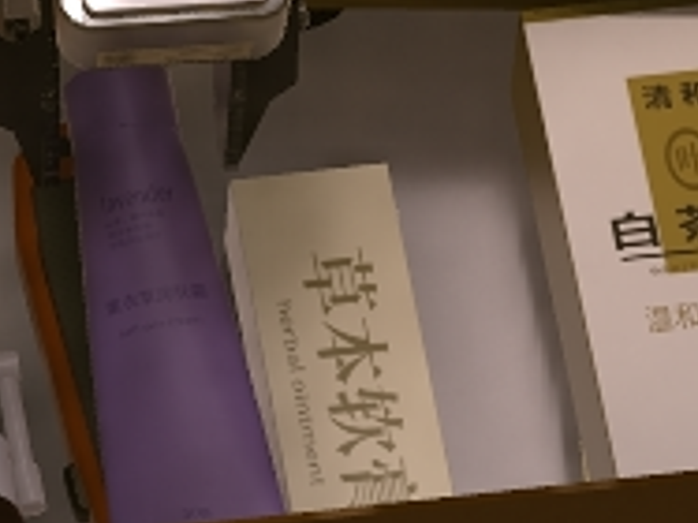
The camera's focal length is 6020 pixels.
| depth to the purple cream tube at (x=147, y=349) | 1.21m |
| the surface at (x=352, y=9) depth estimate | 1.29m |
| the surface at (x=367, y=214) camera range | 1.24m |
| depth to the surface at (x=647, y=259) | 1.20m |
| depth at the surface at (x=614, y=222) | 1.21m |
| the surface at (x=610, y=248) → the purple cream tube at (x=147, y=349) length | 0.09m |
